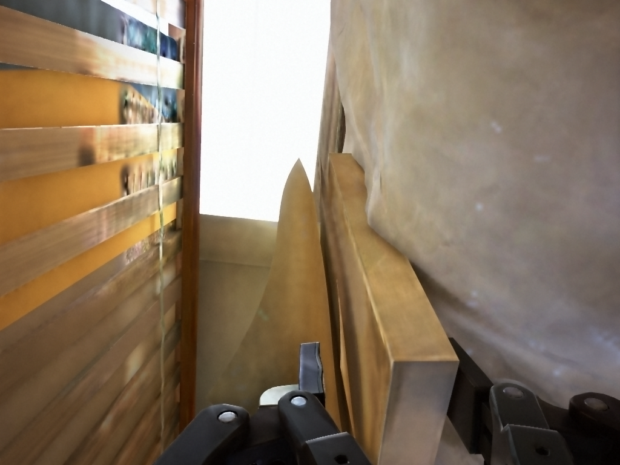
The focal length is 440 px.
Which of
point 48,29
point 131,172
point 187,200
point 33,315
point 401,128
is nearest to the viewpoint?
point 401,128

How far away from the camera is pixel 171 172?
1239 millimetres

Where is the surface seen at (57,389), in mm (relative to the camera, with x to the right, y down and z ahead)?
(-455, 282, 797)

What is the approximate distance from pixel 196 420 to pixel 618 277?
0.380ft

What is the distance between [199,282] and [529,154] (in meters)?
1.40

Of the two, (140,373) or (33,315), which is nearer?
(33,315)

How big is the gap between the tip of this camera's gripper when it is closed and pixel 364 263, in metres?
0.04

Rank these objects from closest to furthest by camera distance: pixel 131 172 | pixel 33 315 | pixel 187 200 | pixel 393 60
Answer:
pixel 393 60
pixel 33 315
pixel 131 172
pixel 187 200

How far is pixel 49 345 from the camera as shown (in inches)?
28.94

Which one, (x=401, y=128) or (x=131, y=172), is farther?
(x=131, y=172)

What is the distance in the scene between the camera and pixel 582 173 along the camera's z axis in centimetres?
10.9

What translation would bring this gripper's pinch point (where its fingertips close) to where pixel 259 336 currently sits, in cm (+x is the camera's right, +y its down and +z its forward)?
(-4.3, -1.0, 0.0)

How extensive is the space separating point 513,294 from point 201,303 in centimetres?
139.2

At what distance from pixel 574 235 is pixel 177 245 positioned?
1.28 meters

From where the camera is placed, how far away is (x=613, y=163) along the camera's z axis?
0.337ft

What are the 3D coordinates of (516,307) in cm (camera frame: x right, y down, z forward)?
(6.9, 2.5, 14.8)

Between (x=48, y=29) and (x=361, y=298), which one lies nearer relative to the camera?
(x=361, y=298)

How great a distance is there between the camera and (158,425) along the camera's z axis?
1.36 m

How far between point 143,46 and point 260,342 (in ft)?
3.32

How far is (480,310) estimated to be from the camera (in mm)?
161

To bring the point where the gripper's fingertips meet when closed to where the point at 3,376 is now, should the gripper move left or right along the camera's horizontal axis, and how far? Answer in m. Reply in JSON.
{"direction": "left", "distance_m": 0.463}

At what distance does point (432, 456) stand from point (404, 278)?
0.208 feet

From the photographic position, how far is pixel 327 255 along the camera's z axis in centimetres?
27.8

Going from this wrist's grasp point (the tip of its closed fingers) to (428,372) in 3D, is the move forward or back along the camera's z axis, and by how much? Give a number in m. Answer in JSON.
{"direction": "back", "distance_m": 0.030}

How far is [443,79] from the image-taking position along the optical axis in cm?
13.7

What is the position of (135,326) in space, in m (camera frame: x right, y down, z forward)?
(-0.422, 0.228, 1.071)

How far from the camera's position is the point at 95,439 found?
933mm
